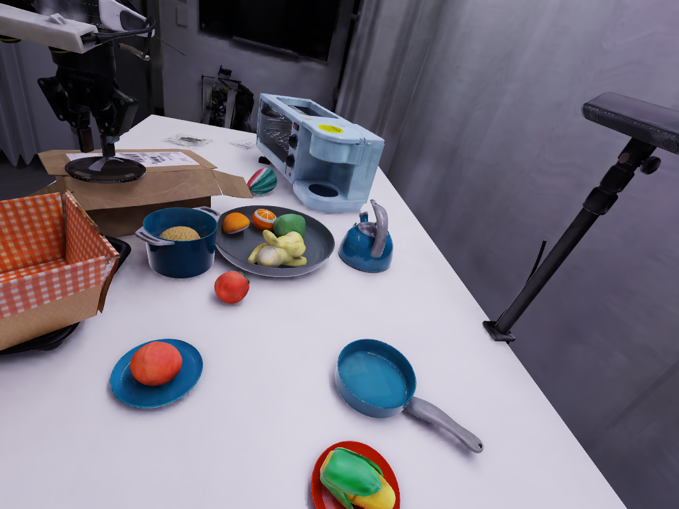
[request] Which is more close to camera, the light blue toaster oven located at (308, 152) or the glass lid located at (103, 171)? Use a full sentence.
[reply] Of the glass lid located at (103, 171) and the light blue toaster oven located at (308, 152), the one nearer the lens is the glass lid.
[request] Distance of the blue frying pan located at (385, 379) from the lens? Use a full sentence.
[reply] The camera is separated from the blue frying pan located at (385, 379) by 0.485 m.
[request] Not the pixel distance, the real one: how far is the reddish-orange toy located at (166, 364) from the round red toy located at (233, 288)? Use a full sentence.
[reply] The segment joining the reddish-orange toy located at (166, 364) and the round red toy located at (233, 288) has a length of 0.159 m.
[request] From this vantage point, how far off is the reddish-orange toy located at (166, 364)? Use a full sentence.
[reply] Looking through the camera, the reddish-orange toy located at (166, 364) is about 0.386 m away.
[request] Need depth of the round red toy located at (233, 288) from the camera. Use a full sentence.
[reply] Along the camera's viewing axis, the round red toy located at (233, 288) is 0.522 m out.
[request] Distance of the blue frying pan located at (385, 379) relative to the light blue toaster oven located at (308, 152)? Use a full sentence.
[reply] Going straight from the light blue toaster oven located at (308, 152) to the blue frying pan located at (385, 379) covers 0.650 m.
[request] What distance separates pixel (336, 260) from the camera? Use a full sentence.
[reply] Relative to the camera, pixel (336, 260) sits at a depth of 0.727 m.
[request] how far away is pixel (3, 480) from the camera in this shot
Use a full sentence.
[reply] The z-distance from the camera to pixel (3, 480) is 0.300 m.
